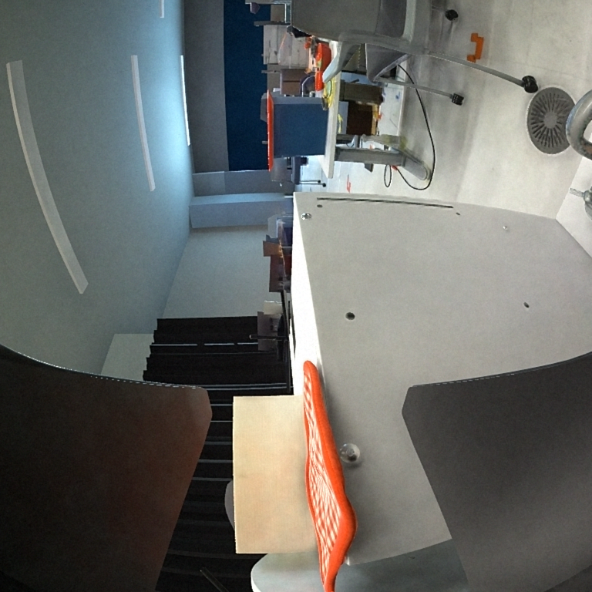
> distance the red checkered potholder at [329, 497] and the spot at [528, 141]
(in inches) Leave out the unit.
44.7
> distance the spot at [395, 433] and the spot at [417, 567]
(in inches) Leave out the unit.
4.3
> distance the spot at [418, 383] and the spot at [361, 15]
(in inches) Leave out the unit.
35.9
> distance the spot at [228, 499] and the spot at [264, 513]
(in inches) Leave out the unit.
63.3
> Are the camera and the red checkered potholder at [329, 497] separated by more than 3 inches? Answer yes or no.
Yes.
